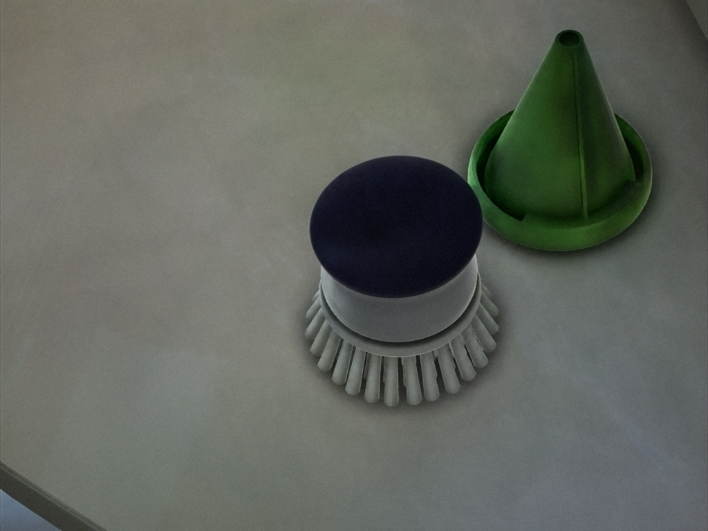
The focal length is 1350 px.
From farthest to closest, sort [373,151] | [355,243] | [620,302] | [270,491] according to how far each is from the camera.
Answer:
[373,151] > [620,302] > [270,491] > [355,243]

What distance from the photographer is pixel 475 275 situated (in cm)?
46.7

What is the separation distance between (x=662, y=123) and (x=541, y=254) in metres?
0.084

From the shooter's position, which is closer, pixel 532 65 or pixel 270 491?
pixel 270 491

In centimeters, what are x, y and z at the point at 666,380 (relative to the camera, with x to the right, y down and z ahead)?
(11.1, 4.1, 48.2)

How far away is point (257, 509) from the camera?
18.37 inches

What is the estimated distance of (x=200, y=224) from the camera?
0.545 meters

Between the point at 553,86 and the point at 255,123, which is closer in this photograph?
the point at 553,86

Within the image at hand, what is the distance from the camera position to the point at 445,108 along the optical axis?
0.570m

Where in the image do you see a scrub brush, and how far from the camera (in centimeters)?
[397, 234], 43.8 centimeters

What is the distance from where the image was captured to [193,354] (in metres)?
0.507

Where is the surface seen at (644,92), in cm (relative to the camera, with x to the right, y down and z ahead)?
(12.1, -7.2, 56.5)

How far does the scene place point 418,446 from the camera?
0.475 meters

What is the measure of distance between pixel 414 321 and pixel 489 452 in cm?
5.6

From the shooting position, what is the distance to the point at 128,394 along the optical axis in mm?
499

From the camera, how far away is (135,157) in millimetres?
570

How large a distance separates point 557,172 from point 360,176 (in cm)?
8.9

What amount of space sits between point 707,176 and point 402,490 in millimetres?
181

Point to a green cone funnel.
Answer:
[599, 164]
